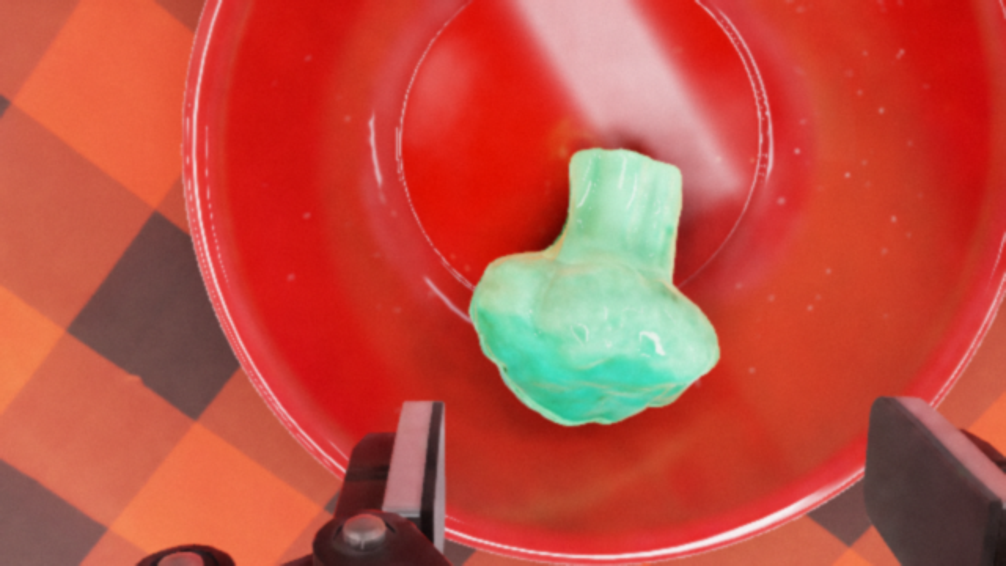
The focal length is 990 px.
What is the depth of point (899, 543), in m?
0.149
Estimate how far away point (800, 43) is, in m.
0.227
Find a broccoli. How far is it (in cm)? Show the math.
Position in the image: (626, 352)
Opposite edges: (474, 314), (672, 269)
Size in pixels = sqrt((672 - 474)^2 + (314 - 269)^2) = 203 px
Actual size ≈ 4.5 cm
Distance from the camera = focal length * actual size / size in pixels = 990 * 4.5 / 203 = 21.9 cm
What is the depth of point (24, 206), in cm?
24.3
